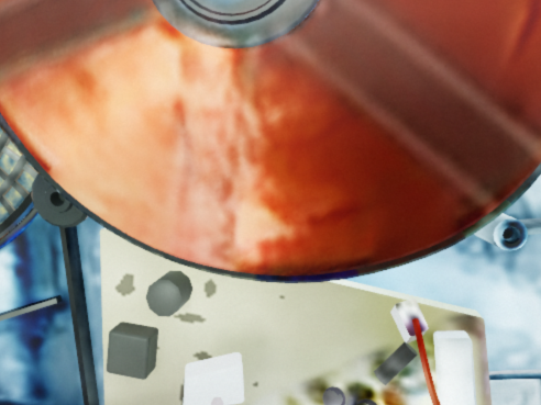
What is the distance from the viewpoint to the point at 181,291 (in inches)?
5.17

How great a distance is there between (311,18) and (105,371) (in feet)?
0.37

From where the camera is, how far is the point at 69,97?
11.5 centimetres

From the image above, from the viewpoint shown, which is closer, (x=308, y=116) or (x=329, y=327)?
(x=308, y=116)

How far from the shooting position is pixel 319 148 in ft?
0.37

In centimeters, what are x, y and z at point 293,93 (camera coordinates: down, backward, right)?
(-2.4, -11.0, 0.5)

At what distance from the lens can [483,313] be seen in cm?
14.2

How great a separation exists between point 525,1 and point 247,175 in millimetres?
66

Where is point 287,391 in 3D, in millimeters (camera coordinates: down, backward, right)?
(51, -139, 4)

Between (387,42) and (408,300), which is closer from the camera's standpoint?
(387,42)

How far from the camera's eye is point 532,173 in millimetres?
111

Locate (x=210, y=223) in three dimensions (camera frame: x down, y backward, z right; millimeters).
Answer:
(5, -120, -14)

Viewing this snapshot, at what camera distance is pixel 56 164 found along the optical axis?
119 millimetres

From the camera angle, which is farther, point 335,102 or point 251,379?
point 251,379

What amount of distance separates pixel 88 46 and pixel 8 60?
0.02 meters

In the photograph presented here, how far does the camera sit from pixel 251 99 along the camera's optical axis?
11.1cm

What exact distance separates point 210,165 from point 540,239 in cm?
8.9

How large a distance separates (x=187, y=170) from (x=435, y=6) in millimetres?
64

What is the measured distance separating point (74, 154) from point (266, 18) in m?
0.06

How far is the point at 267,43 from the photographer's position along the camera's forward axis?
0.353 feet

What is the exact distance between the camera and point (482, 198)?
0.361ft
